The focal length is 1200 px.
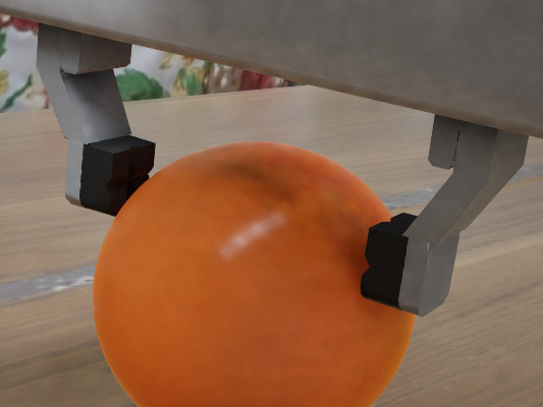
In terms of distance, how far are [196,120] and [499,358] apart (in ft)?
1.288

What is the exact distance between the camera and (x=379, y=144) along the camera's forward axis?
2.713 ft

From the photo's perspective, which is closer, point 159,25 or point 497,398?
point 159,25

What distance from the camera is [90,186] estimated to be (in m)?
0.301

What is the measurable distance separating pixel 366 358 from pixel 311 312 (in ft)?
0.065

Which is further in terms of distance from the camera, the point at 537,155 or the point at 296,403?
the point at 537,155

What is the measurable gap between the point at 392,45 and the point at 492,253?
15.62 inches

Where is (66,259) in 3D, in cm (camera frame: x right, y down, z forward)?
(-9.3, 2.6, 54.2)

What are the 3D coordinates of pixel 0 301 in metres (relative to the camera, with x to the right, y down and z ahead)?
(-0.110, 0.040, 0.487)

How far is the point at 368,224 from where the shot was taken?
0.920 feet

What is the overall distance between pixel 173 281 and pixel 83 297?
245 mm

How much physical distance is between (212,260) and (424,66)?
64mm

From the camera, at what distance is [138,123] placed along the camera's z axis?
0.807 meters

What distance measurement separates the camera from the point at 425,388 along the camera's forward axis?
0.455 meters

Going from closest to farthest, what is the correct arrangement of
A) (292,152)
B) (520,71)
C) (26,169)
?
(520,71), (292,152), (26,169)

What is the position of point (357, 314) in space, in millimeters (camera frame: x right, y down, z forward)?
(19, 25, 270)

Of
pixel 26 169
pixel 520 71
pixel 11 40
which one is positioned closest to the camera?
pixel 520 71

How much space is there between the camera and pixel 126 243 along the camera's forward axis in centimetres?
27.6

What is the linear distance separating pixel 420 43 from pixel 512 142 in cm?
3.2

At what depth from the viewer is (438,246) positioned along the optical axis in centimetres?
26.0

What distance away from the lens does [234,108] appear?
2.909 feet

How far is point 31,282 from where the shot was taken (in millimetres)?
511

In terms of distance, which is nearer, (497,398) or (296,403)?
(296,403)
